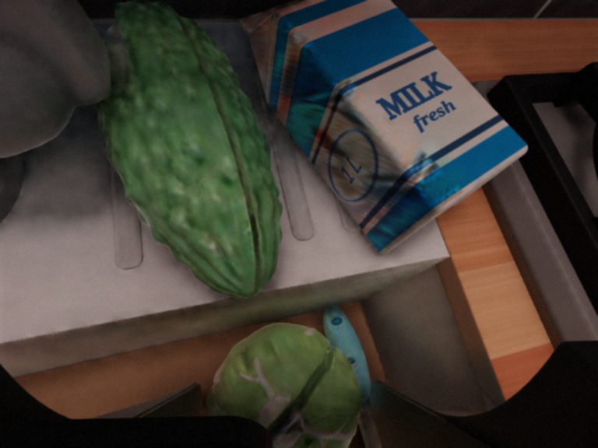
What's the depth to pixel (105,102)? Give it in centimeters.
8.8 cm.
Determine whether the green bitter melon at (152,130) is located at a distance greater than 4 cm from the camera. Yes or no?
Yes.
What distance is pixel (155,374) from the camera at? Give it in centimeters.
17.4 cm.
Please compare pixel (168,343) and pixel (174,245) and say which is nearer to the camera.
Pixel (174,245).
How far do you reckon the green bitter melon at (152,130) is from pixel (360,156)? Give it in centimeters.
5.5 cm.
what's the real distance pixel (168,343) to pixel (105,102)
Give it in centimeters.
13.4 cm.
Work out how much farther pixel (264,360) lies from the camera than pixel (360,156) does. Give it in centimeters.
2.9 cm.
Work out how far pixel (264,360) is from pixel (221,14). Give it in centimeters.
14.0 cm.
